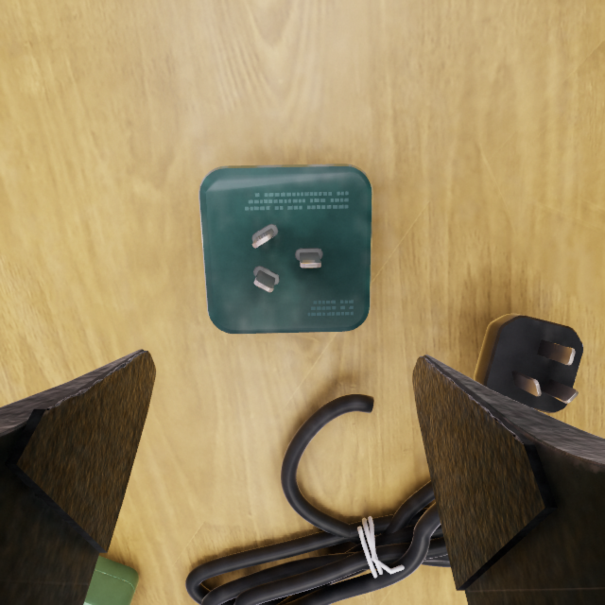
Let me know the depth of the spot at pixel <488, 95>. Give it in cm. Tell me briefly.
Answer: 19.7 cm.
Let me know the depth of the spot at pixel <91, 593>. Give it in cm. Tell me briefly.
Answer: 23.2 cm.
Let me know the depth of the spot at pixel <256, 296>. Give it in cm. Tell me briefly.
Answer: 15.9 cm.
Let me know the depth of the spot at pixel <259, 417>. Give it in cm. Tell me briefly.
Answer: 23.4 cm.
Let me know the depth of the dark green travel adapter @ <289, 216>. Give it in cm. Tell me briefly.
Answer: 15.2 cm.
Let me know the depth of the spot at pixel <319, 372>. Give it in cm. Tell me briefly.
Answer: 22.9 cm.
